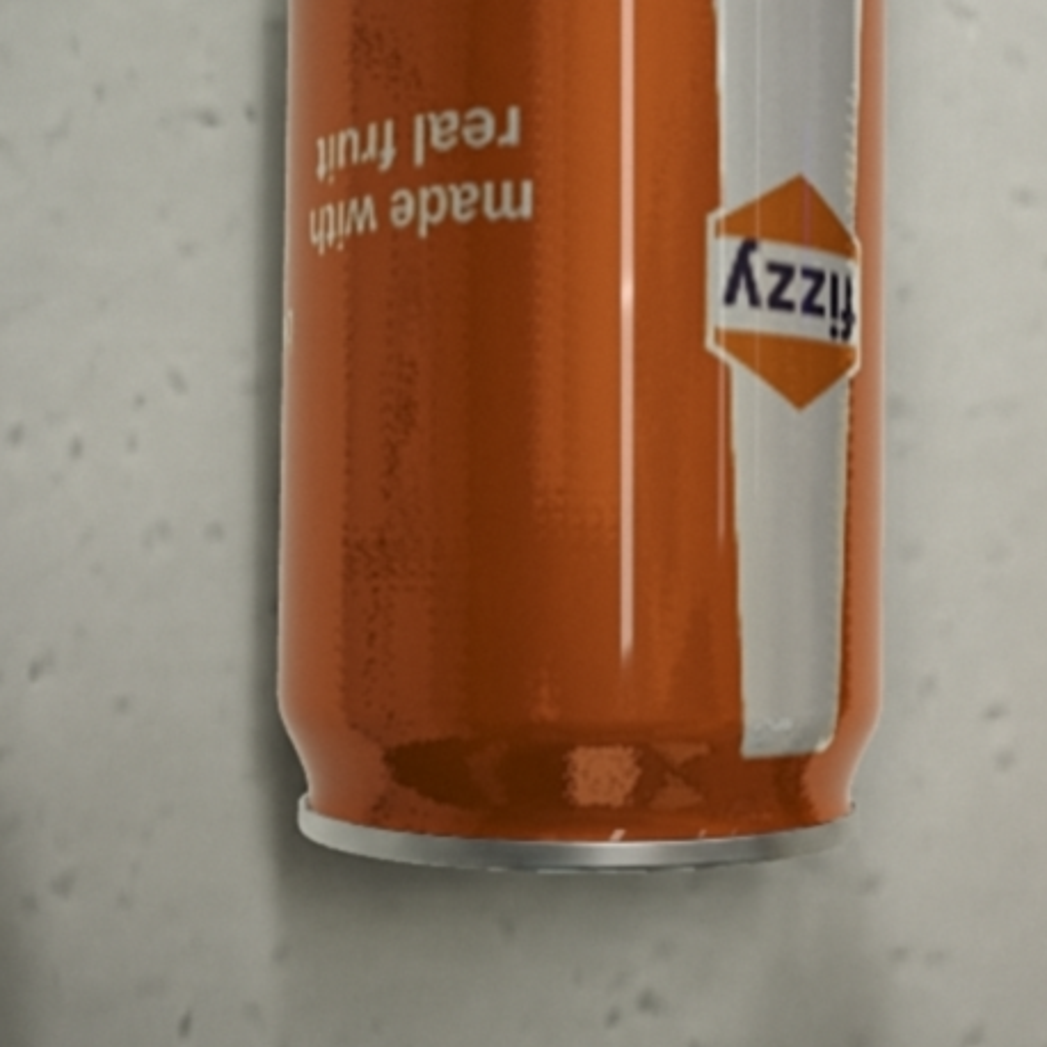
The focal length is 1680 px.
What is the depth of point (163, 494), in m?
0.19
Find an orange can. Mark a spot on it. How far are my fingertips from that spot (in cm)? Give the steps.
Where the fingertips would meet: at (679, 673), depth: about 11.0 cm
Orange can: at (481, 69), depth: about 13.6 cm
Forward = object depth - fingertip depth = 13.6 - 11.0 = 2.6 cm
Right of the fingertips: about -1.5 cm
Down from the fingertips: about -4.7 cm
Distance = sqrt(forward^2 + right^2 + down^2) = sqrt(2.6^2 + (-1.5)^2 + (-4.7)^2) = 5.6 cm
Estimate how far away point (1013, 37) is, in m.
0.19
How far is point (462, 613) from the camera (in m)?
0.14
